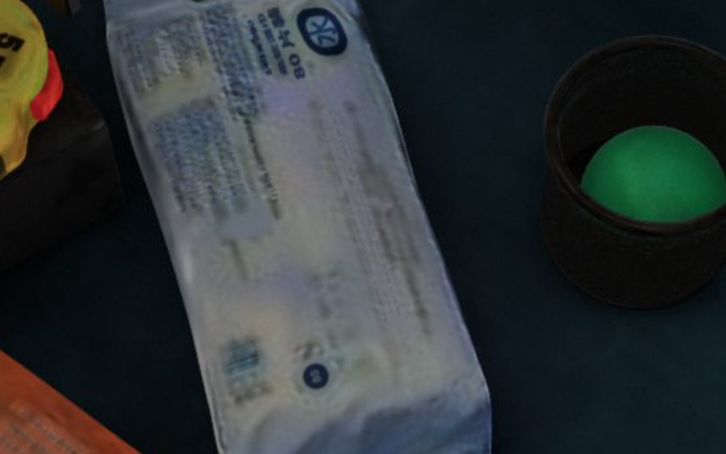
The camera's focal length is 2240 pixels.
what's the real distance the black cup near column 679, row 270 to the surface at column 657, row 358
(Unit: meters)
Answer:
0.044
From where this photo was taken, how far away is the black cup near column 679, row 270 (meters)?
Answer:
0.936
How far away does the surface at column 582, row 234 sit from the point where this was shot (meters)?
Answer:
0.927
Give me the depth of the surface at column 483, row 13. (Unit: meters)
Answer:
1.032
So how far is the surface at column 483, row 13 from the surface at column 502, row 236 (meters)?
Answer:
0.114
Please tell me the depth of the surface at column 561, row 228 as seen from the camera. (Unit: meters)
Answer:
0.945
